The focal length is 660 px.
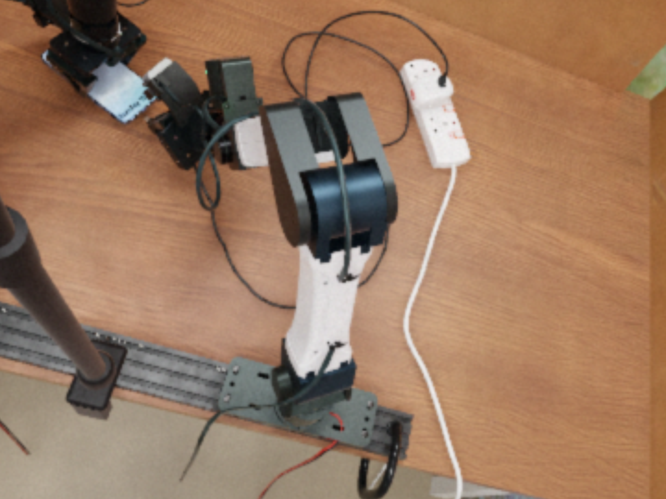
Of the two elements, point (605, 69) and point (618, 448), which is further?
point (605, 69)

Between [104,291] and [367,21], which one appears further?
[367,21]

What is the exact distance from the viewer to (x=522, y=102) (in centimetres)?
119.4

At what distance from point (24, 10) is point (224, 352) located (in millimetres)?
599

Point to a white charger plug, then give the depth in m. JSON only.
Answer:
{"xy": [431, 91], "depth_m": 1.074}

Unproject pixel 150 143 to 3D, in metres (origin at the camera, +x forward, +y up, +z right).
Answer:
(0.989, 0.157, -0.264)

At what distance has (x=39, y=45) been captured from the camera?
100.3 centimetres

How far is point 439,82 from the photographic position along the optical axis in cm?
107.0

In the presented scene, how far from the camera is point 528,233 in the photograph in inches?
42.95

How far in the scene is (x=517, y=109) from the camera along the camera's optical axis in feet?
3.884

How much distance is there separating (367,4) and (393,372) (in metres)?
0.669

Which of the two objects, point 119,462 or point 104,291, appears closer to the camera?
point 104,291

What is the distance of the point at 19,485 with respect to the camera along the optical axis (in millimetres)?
1454

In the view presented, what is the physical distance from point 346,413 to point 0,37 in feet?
2.405

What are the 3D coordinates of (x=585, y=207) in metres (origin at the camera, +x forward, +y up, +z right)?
(1.140, 0.075, 0.452)

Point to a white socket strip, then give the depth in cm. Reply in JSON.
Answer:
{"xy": [443, 152], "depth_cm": 107.8}

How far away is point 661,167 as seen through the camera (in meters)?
1.176

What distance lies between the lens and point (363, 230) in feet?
1.891

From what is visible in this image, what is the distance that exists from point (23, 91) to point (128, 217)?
0.790ft
